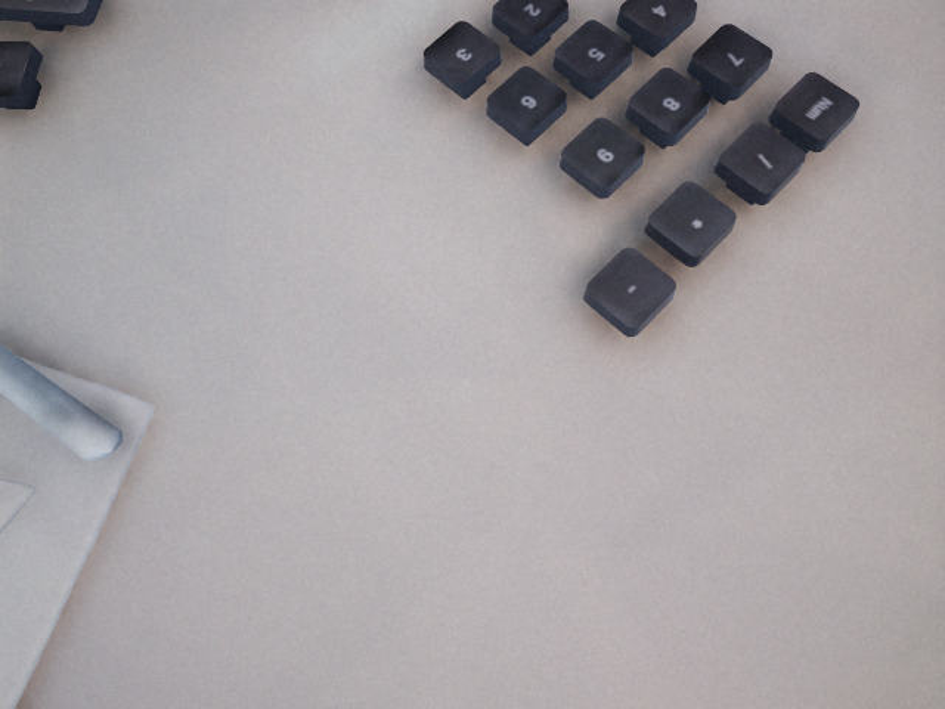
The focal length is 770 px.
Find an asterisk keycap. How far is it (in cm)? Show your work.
Position in the image: (690, 228)
Opposite edges: (667, 252), (713, 195)
Span in the image = √((713 - 667)² + (252 - 195)²) = 73 px
Physical span ≈ 1.7 cm
Distance from the camera = focal length × physical span / span in the image = 770 × 1.7 / 73 = 17.9 cm
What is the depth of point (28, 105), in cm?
21.1
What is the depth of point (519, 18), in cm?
19.8
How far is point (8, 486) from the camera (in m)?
0.169
